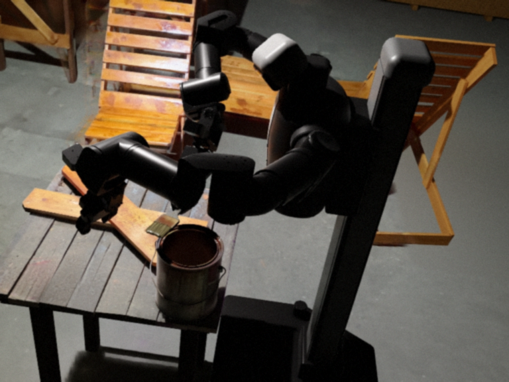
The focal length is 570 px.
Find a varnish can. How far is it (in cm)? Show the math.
Pixel: (191, 290)
Edges: (184, 224), (192, 321)
Size in the image = √((192 - 184)² + (321 - 224)²) = 97 px
Actual size ≈ 25.4 cm
Depth = focal length · actual size / size in the image = 570 · 25.4 / 97 = 149.3 cm
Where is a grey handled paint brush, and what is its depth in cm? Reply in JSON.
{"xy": [158, 229], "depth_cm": 140.0}
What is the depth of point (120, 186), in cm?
120.8
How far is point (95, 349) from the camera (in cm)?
234.2
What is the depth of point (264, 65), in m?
1.356
